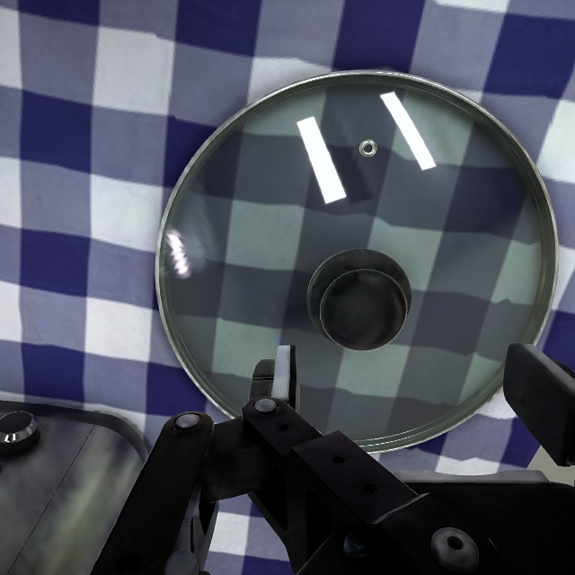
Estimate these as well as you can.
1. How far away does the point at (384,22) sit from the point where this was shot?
approximately 250 mm
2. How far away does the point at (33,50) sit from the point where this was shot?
approximately 257 mm
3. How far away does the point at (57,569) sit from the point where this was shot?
approximately 227 mm
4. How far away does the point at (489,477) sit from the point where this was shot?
approximately 93 mm
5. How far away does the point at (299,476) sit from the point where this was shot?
approximately 91 mm
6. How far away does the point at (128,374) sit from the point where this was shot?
approximately 320 mm
